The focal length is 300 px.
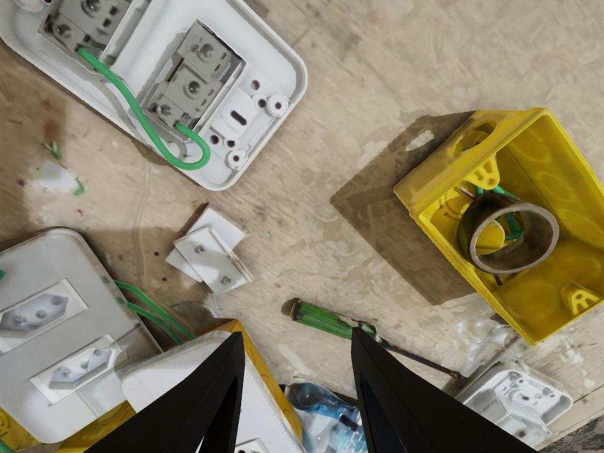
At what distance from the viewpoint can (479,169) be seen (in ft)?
0.417

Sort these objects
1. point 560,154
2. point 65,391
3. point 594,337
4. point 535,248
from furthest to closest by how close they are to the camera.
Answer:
point 594,337 → point 65,391 → point 535,248 → point 560,154

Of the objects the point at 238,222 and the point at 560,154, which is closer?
the point at 560,154

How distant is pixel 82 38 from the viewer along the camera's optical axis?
11.9cm

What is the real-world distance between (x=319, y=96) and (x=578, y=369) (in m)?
0.282

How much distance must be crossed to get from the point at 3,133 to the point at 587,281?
325mm

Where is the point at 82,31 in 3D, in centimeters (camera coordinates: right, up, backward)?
(-8.6, 7.6, -11.8)

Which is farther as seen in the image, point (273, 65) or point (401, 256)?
point (401, 256)

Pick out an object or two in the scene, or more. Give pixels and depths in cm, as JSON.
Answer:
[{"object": "brown ring", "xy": [543, 243], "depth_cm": 16.1}, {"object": "green screwdriver", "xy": [317, 321], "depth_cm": 19.9}]

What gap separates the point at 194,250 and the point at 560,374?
0.949ft

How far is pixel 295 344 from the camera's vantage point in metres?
0.221

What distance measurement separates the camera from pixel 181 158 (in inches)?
6.48

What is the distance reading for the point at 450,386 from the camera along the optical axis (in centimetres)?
23.9

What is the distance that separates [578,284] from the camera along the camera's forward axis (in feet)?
0.540

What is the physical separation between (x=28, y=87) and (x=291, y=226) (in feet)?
0.506

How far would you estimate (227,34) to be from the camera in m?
0.144

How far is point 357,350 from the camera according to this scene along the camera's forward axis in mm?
101

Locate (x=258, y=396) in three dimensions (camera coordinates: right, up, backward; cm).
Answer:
(-2.5, -9.9, -17.6)
